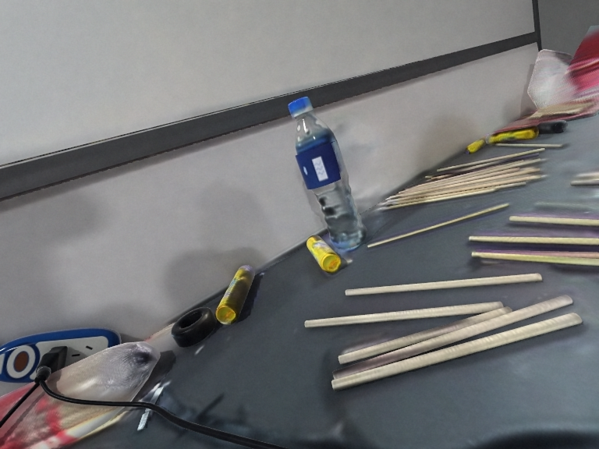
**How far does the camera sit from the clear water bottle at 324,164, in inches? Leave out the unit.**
13.9

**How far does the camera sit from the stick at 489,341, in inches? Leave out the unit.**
6.7

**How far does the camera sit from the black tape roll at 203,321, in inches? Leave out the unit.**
12.1

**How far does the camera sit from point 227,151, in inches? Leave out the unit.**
16.4

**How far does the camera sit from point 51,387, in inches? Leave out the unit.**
9.5

